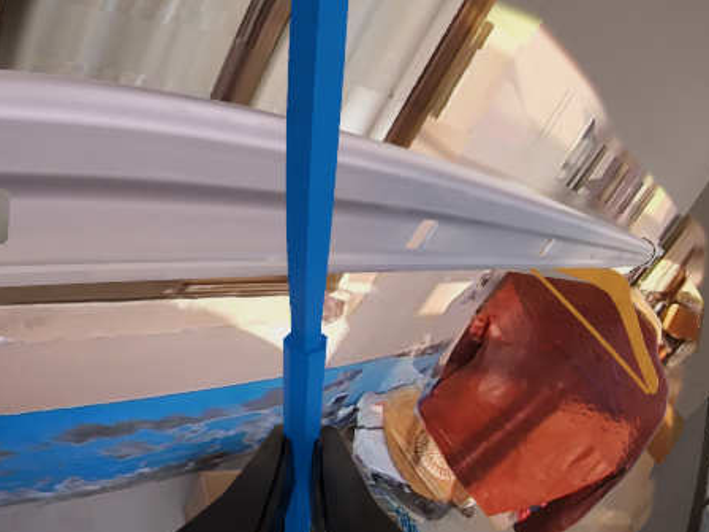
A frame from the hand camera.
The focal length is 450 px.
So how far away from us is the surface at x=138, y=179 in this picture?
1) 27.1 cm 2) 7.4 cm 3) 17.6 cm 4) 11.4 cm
4
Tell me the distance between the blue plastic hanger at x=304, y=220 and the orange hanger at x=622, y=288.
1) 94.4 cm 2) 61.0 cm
1
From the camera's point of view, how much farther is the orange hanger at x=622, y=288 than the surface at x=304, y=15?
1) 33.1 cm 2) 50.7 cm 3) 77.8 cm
3
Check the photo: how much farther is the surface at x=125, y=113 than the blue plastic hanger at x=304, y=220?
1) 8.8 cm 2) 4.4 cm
2
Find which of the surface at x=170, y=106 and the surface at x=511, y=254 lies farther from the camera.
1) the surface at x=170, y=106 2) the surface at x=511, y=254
2
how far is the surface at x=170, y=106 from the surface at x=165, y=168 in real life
1.6 cm
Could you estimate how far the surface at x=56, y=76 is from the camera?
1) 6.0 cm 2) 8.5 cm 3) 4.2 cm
2
